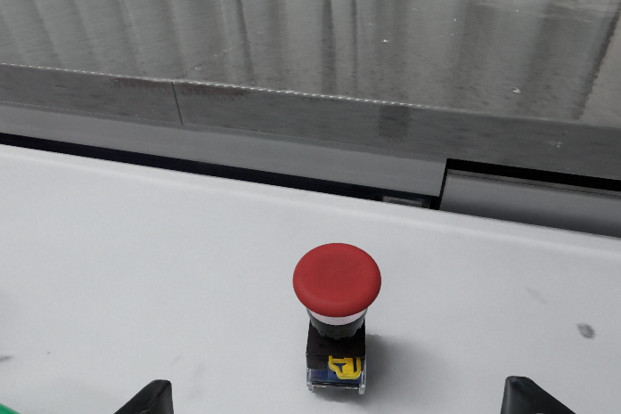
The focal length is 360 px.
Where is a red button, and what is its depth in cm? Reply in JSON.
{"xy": [337, 308], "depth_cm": 14.1}
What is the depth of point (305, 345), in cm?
20.6
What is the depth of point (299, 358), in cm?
20.0
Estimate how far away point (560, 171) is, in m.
0.247
